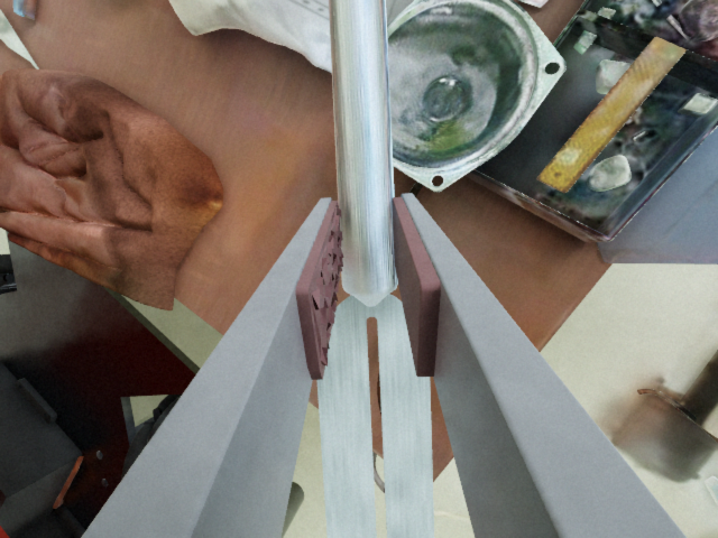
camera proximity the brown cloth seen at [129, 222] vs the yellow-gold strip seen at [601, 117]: the yellow-gold strip
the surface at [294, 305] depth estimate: 0.04m
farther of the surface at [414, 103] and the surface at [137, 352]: the surface at [137, 352]
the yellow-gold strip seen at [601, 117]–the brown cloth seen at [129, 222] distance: 0.29m
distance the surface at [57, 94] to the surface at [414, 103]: 0.27m
